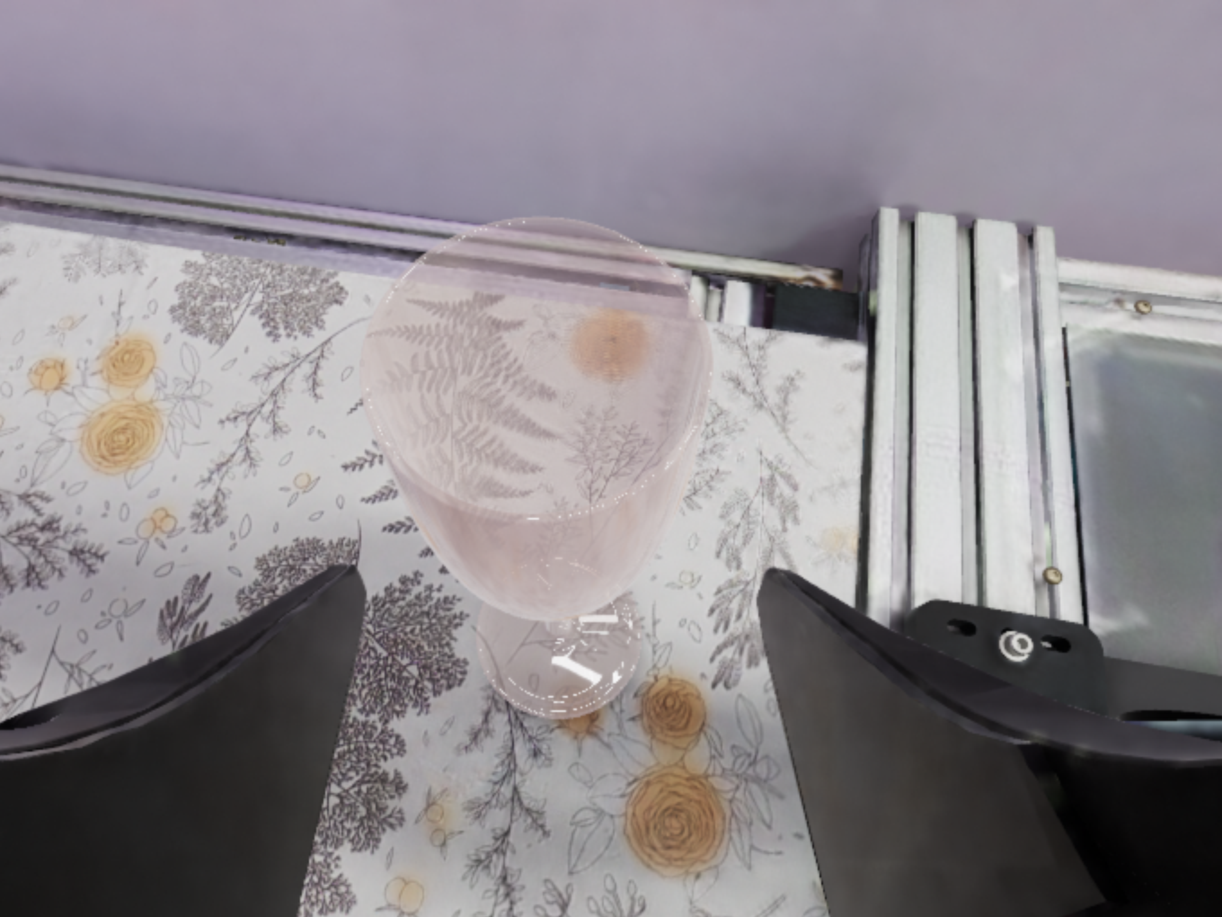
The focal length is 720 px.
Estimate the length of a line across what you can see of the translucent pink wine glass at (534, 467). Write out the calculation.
True size ≈ 5.0 cm
Opposite edges: (416, 524), (711, 384)
Size in pixels = √((711 − 416)² + (524 − 384)²) = 327 px
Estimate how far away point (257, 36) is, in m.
0.35
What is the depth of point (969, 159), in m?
0.35
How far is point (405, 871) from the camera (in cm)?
27.4
